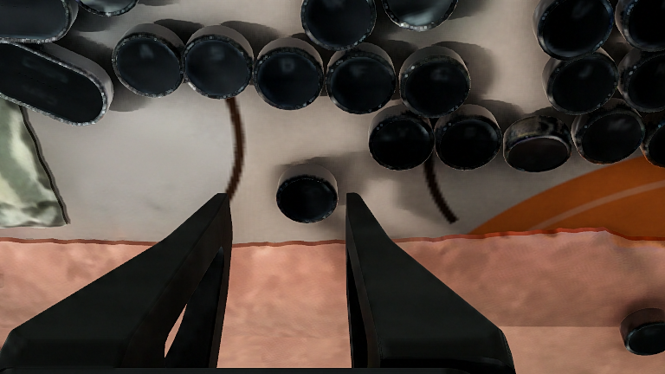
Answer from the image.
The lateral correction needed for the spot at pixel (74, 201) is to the left.
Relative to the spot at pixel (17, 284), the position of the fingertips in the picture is higher.
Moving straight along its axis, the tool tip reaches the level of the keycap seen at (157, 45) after 0.5 centimeters.
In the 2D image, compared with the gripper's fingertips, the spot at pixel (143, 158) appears higher.
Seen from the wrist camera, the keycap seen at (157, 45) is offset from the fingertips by 2.8 centimeters left.
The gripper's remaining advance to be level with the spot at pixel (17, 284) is 1.3 centimeters.
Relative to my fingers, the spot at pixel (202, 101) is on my left.
